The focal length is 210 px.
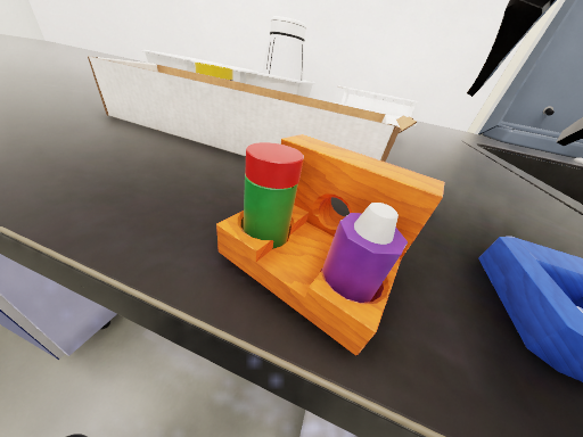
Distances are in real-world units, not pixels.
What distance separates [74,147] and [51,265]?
0.108 meters

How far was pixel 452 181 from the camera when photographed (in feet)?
0.716

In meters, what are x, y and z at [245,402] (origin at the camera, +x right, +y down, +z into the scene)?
(-0.161, 0.641, 0.717)

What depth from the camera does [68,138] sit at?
15.5 centimetres

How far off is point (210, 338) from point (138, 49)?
126.5cm

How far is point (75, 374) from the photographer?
27.74 inches

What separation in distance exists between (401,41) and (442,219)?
2.368 ft

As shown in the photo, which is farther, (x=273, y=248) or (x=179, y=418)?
(x=179, y=418)

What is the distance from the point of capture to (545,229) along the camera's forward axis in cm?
15.8

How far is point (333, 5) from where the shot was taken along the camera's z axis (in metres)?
0.608

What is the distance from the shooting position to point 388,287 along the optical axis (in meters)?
0.063

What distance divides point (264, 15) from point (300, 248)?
906mm

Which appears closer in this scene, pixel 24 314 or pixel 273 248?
pixel 273 248

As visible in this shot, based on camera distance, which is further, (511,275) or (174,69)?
(174,69)

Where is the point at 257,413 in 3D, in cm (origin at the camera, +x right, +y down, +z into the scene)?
(-11.4, 66.3, 69.8)

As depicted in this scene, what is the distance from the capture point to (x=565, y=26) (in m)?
0.490

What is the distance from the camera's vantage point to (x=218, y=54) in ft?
2.552

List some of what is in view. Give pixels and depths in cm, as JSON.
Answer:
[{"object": "red cylinder", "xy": [277, 166], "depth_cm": 5.8}, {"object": "purple container", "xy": [355, 258], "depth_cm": 5.2}, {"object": "green cylinder", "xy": [265, 224], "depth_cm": 7.0}, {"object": "cardboard container", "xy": [153, 89], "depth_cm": 17.5}, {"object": "white container", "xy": [279, 24], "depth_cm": 51.5}]
